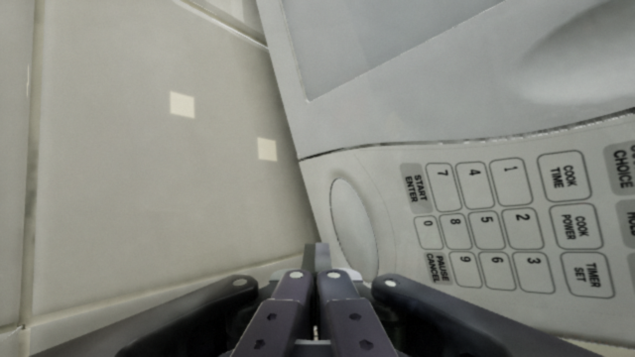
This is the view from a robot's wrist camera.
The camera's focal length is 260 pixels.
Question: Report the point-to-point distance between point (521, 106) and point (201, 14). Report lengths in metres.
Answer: 0.170 m

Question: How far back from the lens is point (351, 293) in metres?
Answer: 0.078 m

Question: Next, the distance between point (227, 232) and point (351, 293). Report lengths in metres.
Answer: 0.087 m

